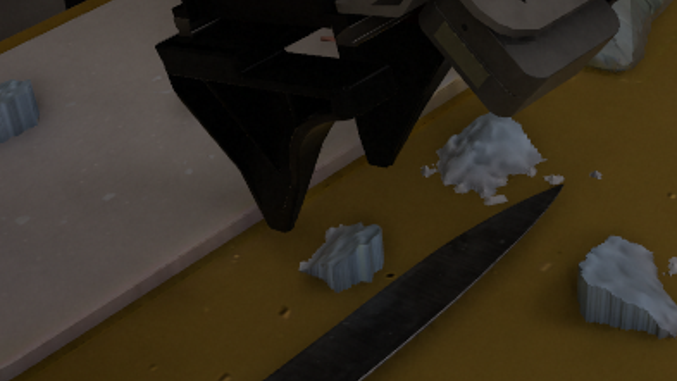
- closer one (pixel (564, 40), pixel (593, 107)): Pixel (564, 40).
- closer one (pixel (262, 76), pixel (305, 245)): Pixel (262, 76).
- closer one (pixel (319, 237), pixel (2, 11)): Pixel (319, 237).
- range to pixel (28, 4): 1115 mm.
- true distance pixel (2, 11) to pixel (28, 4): 24 mm.
